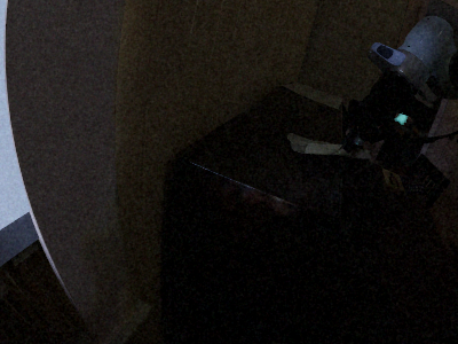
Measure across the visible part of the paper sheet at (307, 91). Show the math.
Real size ~ 26.3 cm
Endpoints: (286, 84), (341, 104)
Size in the image = sqrt((341 - 286)**2 + (104 - 84)**2) = 59 px
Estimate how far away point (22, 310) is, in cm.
21.4
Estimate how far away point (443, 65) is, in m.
0.384
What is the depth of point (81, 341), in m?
0.325
